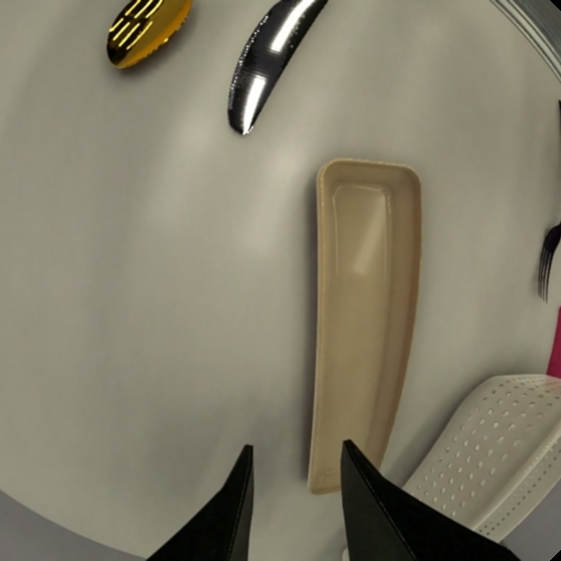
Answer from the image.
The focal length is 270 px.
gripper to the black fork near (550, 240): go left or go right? Right
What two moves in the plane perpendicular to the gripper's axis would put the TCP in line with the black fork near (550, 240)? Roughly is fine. 22 cm right, 11 cm up
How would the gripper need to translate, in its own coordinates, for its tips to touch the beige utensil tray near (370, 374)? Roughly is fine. 5 cm right, 2 cm up, 5 cm forward
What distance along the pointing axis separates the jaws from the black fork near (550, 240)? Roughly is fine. 5 cm
